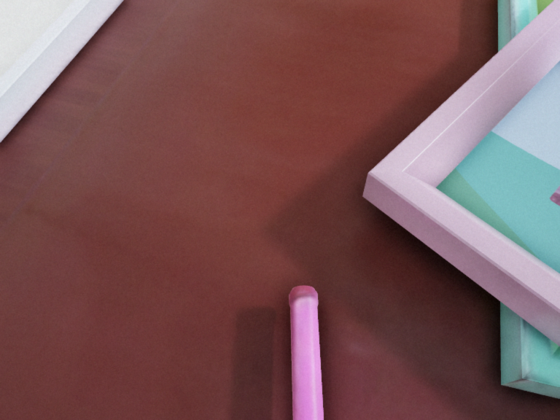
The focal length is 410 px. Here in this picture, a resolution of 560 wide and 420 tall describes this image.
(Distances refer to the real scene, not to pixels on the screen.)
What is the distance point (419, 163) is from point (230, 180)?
6.4cm

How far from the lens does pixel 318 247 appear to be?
13.2cm

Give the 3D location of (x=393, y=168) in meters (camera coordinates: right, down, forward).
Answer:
(0.031, -0.011, 0.112)

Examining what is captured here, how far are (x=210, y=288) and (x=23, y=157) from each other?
0.301ft

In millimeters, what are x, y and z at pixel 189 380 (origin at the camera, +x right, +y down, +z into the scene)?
(-25, 47, 114)

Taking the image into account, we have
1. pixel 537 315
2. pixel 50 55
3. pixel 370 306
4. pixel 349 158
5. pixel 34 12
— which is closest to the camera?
pixel 537 315

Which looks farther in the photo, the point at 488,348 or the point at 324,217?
the point at 324,217

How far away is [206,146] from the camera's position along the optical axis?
0.154 metres

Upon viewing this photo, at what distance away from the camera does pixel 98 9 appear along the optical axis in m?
0.185

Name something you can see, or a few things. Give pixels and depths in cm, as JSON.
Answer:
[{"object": "pink writing utensil", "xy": [311, 403], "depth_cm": 9.5}]

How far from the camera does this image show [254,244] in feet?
0.437

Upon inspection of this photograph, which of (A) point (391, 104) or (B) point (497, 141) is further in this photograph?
(A) point (391, 104)

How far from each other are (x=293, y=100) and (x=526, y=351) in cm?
11.3

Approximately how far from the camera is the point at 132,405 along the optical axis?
11.2 centimetres

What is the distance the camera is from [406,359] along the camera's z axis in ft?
0.373

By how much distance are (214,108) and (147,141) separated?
29 mm

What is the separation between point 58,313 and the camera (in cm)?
12.5

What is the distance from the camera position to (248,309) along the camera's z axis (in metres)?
0.123
